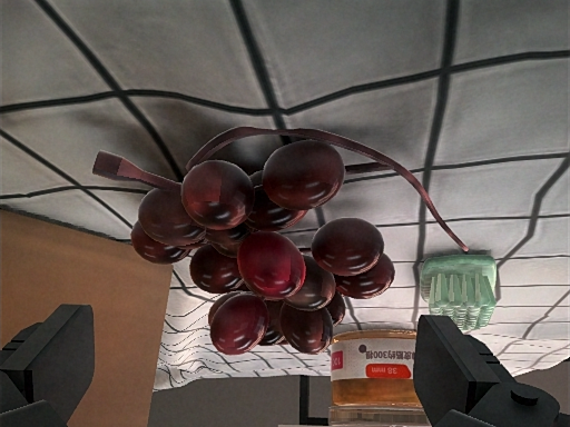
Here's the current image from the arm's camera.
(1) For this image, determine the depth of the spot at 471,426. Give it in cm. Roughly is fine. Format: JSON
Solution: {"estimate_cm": 8}
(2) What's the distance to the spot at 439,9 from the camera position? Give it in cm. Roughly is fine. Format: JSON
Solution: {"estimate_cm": 10}
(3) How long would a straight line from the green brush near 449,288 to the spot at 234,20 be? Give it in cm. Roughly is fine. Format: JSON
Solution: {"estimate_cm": 17}
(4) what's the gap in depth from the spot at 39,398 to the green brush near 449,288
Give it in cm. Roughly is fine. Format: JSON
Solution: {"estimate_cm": 12}
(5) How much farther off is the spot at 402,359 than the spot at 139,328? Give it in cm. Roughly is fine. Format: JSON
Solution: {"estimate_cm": 16}
